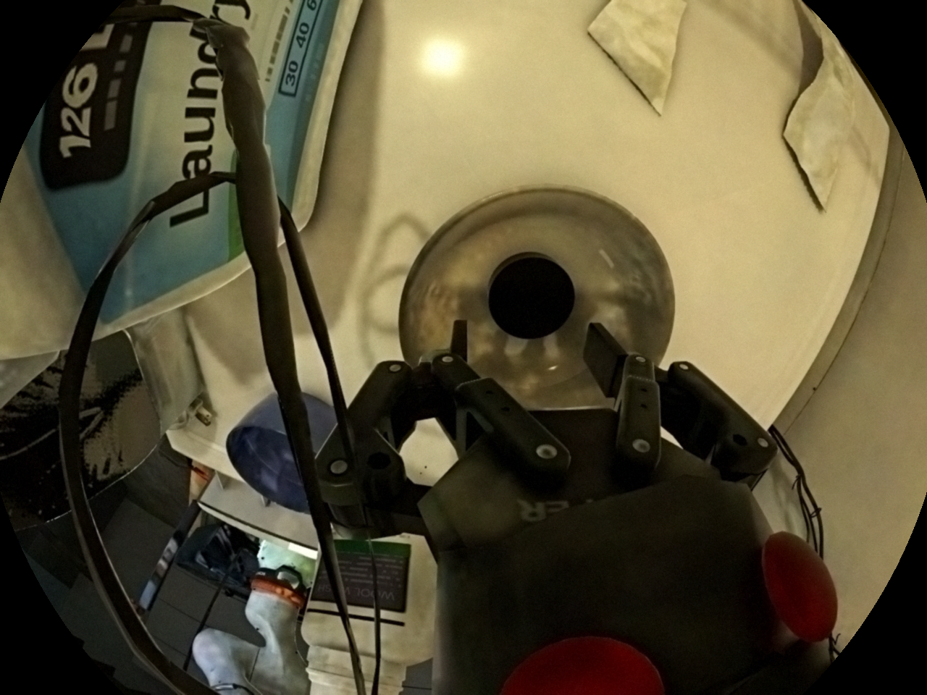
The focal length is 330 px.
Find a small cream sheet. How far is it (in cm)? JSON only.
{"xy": [647, 64], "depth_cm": 11.6}
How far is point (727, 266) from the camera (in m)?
0.18
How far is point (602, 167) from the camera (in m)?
0.16
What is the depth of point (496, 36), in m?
0.12
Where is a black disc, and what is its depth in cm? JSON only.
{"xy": [518, 303], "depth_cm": 18.2}
